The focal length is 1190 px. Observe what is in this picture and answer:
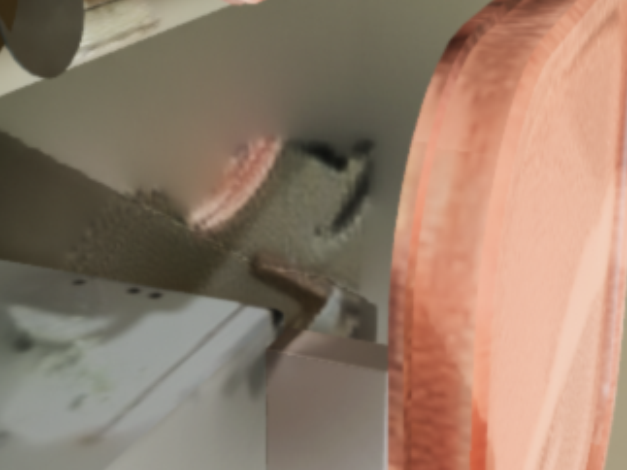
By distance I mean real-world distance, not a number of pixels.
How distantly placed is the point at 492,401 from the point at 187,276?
0.61 m

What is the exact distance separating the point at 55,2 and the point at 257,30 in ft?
1.28

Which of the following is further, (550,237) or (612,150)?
(612,150)

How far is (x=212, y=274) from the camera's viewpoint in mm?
708

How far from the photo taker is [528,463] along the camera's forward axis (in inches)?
5.98

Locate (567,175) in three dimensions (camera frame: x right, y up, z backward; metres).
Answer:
(0.033, 0.008, -0.151)

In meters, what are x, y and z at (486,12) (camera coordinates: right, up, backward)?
(0.018, 0.023, -0.122)

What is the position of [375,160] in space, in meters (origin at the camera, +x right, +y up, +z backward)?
(0.034, 0.040, -0.641)

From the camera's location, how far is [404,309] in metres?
0.10

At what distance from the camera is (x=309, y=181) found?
66.1 centimetres

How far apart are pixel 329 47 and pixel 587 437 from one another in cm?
44.5

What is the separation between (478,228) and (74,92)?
0.62 m

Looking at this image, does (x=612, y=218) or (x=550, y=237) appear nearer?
(x=550, y=237)

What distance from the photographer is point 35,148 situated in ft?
2.39

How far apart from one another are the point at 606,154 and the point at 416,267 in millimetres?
87

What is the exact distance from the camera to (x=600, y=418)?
0.21 metres

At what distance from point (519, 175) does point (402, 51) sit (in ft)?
1.69

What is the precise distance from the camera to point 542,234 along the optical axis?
0.14 meters

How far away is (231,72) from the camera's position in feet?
2.16

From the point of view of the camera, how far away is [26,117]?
724 millimetres
